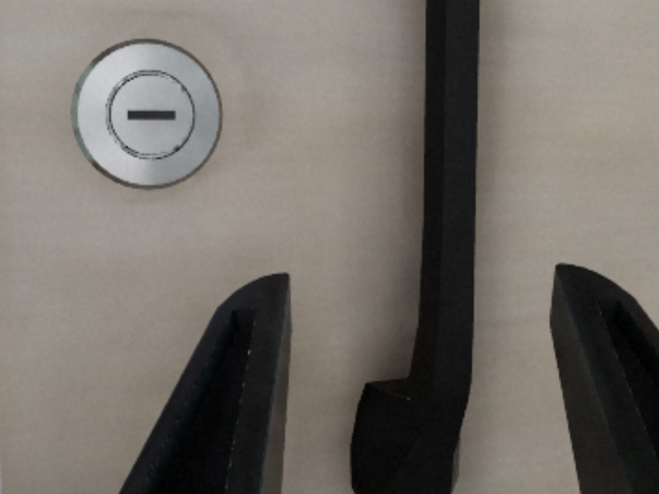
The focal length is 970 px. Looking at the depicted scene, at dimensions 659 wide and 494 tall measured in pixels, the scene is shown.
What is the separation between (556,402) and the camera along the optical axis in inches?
7.00

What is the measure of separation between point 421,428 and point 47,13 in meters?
0.083

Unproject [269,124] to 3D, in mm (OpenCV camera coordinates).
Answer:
(-9, -19, 151)

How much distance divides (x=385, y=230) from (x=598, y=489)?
0.072 m

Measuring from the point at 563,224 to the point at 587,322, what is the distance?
69 millimetres

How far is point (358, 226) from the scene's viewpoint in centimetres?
15.9

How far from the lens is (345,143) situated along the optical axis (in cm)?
15.6

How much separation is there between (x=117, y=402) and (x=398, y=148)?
0.060 meters

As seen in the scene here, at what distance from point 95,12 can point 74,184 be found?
0.082ft

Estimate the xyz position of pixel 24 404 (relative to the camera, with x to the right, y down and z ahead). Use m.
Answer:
(-0.045, 0.023, 0.145)

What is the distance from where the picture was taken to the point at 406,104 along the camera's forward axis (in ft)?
0.521

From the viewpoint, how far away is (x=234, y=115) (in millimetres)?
149

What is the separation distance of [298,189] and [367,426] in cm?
4.1

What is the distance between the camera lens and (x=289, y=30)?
15.0 centimetres

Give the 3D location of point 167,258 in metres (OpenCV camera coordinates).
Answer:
(-0.025, 0.002, 0.149)

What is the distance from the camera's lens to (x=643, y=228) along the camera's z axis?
0.179 metres

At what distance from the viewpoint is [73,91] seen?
0.461ft

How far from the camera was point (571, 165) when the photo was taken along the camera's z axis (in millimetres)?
171
